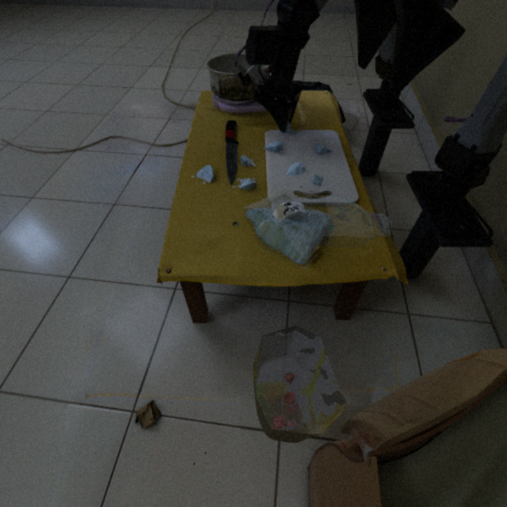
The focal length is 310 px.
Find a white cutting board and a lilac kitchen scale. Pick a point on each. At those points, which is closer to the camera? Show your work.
White cutting board: at (280, 162), depth: about 78.7 cm
Lilac kitchen scale: at (246, 105), depth: about 95.3 cm
Compare the depths: 78.7 < 95.3
Closer to the camera: white cutting board
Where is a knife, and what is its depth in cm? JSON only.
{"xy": [230, 149], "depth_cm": 83.1}
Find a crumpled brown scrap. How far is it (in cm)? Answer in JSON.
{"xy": [150, 409], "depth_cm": 62.7}
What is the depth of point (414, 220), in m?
0.999
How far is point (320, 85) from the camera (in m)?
1.410
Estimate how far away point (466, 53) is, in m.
1.025
